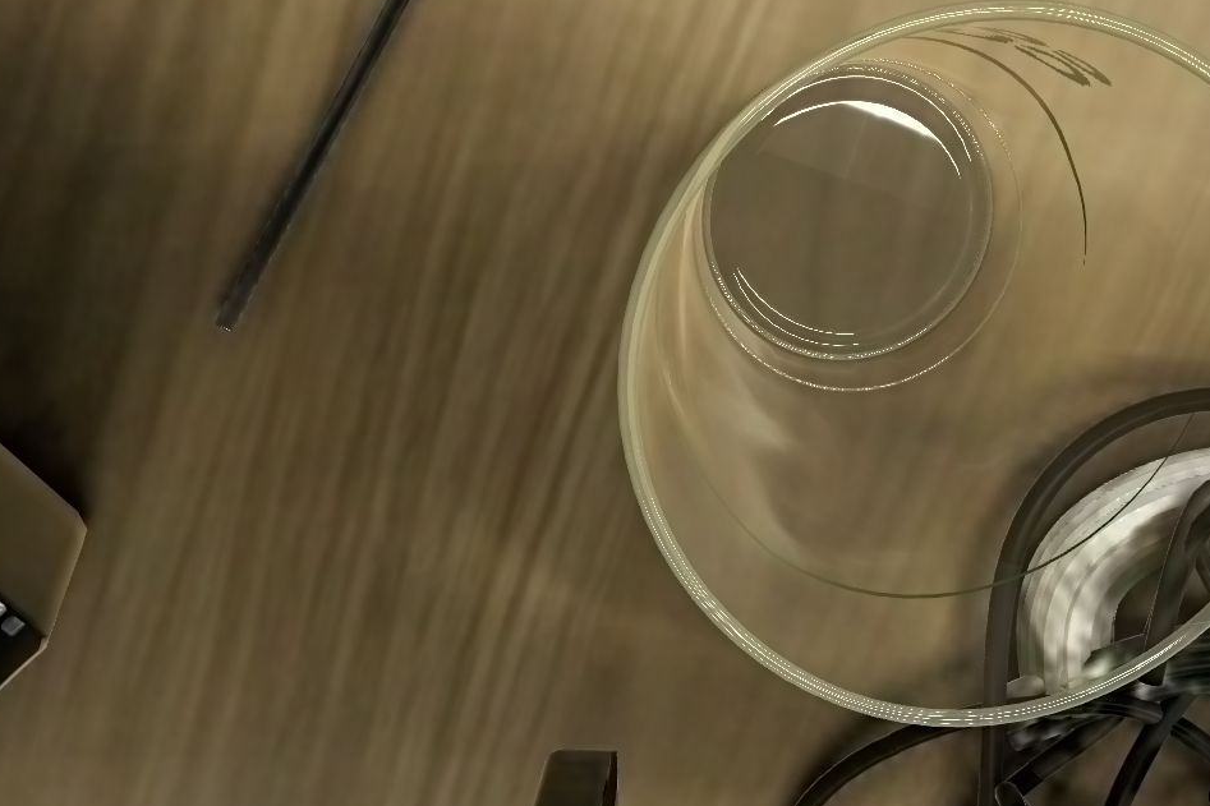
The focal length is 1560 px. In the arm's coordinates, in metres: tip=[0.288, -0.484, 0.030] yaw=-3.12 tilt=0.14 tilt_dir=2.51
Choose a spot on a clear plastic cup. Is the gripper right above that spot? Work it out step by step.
Clear plastic cup: at (966, 242)
Spot straight below the gripper: (834, 449)
Error right in the picture ≈ 0.032 m
Error up in the picture ≈ 0.030 m
Picture right, in the arm's axes = (cos(yaw), sin(yaw)) = (cos(-3.12), sin(-3.12)) = (-1.000, -0.022)
Picture up, in the arm's axes = (-sin(yaw), cos(yaw)) = (0.022, -1.000)
Move = error right × picture right + error up × picture up = 0.032 × (-1.000, -0.022) + 0.030 × (0.022, -1.000) = (-0.031, -0.031) m
Target = tip + move = (0.288, -0.484) + (-0.031, -0.031) = (0.257, -0.515) m
Distance to move = √((-0.031)² + (-0.031)²) = 0.044 m
Lined up (within 0.02 m)? 0.044 ≥ 0.02, so no
